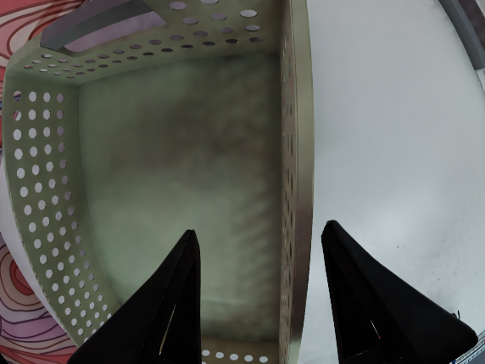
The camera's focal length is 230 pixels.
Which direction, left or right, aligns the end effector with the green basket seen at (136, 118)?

left

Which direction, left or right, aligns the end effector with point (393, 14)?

right

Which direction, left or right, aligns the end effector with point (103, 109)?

left

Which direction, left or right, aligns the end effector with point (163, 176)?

left

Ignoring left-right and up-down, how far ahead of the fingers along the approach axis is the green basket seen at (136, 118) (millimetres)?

about 93 mm

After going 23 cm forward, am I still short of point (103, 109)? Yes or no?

no

